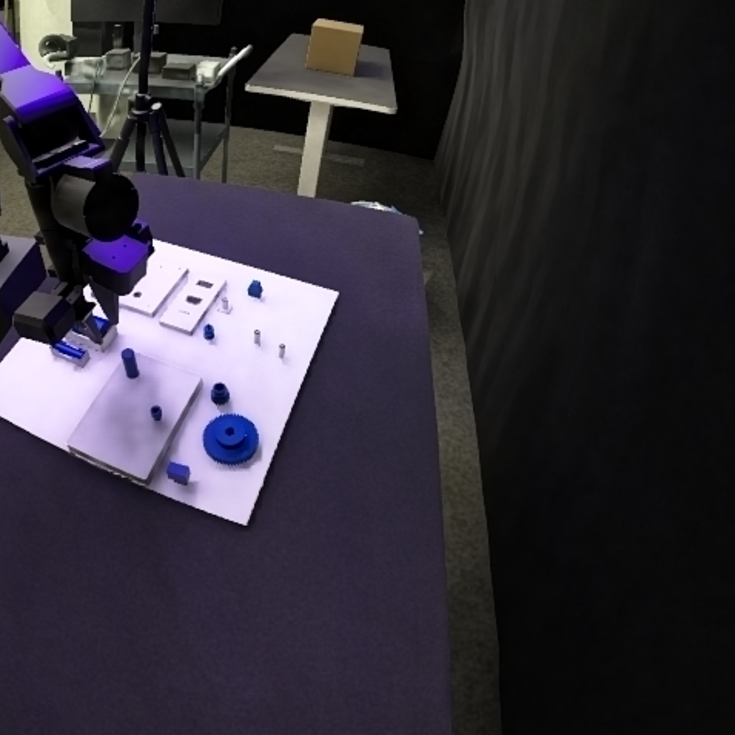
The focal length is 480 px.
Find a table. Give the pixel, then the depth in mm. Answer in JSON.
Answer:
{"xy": [281, 65], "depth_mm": 1787}

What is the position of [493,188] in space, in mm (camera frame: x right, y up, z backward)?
(516, 724, -1824)

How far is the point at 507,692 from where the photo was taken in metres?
1.056

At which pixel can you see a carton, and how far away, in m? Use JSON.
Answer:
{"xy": [333, 57], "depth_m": 1.765}

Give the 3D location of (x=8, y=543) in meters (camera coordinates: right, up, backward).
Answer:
(-0.367, -0.190, -0.380)

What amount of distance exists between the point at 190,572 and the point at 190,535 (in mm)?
39

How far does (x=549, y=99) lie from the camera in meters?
1.213

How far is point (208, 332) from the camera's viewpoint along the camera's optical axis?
0.595 m

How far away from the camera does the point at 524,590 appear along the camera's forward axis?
3.705 ft

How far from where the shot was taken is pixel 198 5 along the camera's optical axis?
4.066 feet

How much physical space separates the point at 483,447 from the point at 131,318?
1.275 metres

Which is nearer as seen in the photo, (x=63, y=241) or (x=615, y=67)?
(x=63, y=241)

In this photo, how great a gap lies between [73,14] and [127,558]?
1.888m

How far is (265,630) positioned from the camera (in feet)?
1.313

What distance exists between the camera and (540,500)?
114.9 cm

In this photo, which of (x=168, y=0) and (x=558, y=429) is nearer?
(x=558, y=429)

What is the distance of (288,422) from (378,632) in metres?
0.257

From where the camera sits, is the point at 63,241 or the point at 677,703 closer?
the point at 63,241

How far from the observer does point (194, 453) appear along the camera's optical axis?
0.499 metres
